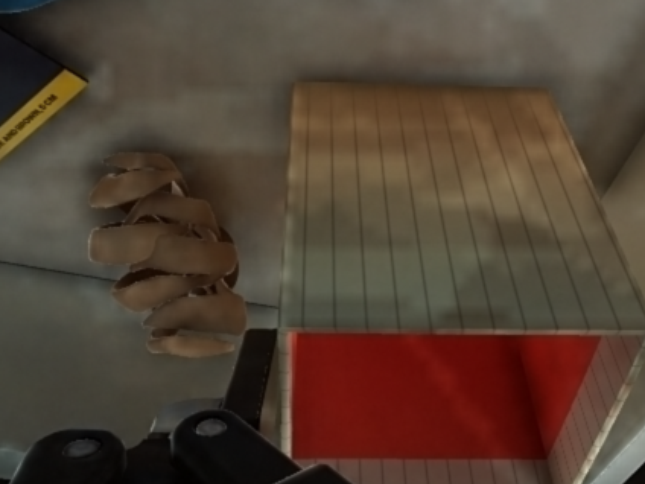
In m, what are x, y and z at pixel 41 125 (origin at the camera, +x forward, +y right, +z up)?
(0.203, -0.080, 0.033)

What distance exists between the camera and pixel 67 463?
0.335ft

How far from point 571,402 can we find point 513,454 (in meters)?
0.026

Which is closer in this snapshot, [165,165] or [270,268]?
[165,165]

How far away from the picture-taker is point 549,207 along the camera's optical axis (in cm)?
15.4

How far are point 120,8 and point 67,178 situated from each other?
0.198ft

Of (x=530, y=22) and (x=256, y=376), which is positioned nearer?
(x=256, y=376)

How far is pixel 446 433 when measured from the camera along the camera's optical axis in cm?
19.0

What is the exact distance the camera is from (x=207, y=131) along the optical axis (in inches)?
8.04

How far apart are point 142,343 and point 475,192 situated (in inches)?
4.94

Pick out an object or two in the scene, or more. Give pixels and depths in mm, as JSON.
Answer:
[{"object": "tan hair clip", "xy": [180, 259], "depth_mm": 194}, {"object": "box", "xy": [479, 239], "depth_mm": 146}]

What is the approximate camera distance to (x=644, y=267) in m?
0.192

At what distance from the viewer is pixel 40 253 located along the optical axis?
237 mm

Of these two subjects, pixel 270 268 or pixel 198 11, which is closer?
pixel 198 11

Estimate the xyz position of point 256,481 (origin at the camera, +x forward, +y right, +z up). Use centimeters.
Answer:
(9.8, -0.9, -3.3)

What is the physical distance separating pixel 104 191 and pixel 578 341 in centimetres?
13.3

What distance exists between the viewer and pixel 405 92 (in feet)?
0.619

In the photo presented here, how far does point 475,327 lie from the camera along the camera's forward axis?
0.129m
